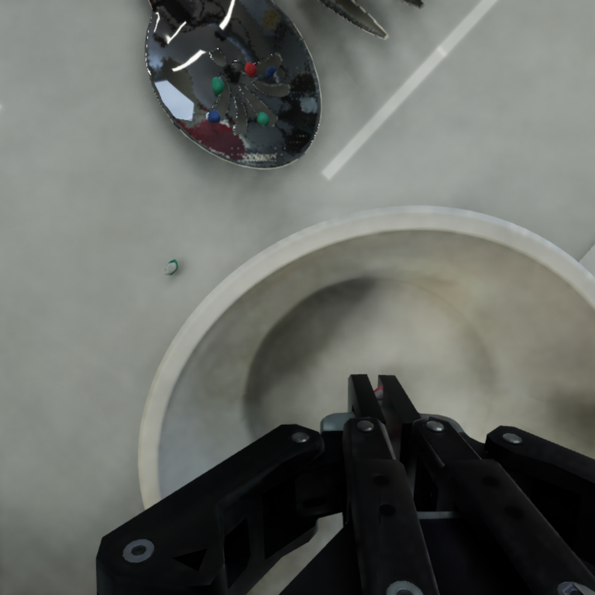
Is the metal spoon at pixel x=176, y=66 more remote from the camera than the spot at x=306, y=456? Return a boolean.
true
I'm trying to figure out if the spot at x=566, y=337 or the spot at x=468, y=161 is closer to the camera. Which?
spot at x=566, y=337
Estimate the distance between the camera and the spot at x=565, y=366. Answer in cm. Digits only.
14.6
which is nearer, the spot at x=190, y=88 or the spot at x=209, y=554
spot at x=209, y=554
Give me the range from the camera to the spot at x=227, y=201. Answer in cm. Digits only.
16.8
I want to know how far the metal spoon at pixel x=176, y=66 is from the spot at x=209, y=554. Answer in cm. Digits only.
15.0
I need the actual distance from the spot at x=227, y=201 to the spot at x=306, y=456, not the on-screen one. Answer in cm. Digits only.
10.2
